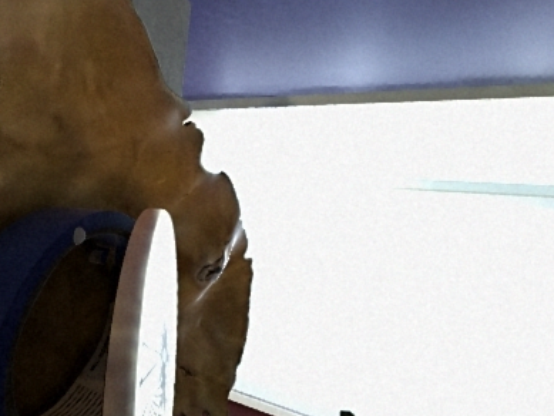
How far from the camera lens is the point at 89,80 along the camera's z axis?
108mm

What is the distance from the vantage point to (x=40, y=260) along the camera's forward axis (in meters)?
0.085

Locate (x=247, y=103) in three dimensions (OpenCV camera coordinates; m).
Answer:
(-0.068, -0.174, 0.563)

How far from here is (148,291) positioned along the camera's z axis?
3.18 inches

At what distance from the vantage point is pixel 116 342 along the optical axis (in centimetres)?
6.8

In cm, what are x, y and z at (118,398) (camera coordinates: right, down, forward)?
(-3.4, 3.9, 6.5)

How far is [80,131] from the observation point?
0.117 meters

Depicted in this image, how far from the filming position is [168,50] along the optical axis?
215 mm

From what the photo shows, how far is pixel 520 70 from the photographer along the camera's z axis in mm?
464

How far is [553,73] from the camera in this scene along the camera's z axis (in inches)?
18.61

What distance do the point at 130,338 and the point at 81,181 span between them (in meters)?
0.090

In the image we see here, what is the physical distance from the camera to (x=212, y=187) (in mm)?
206

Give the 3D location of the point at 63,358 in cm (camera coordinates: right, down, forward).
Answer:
(-10.0, 6.9, 13.5)
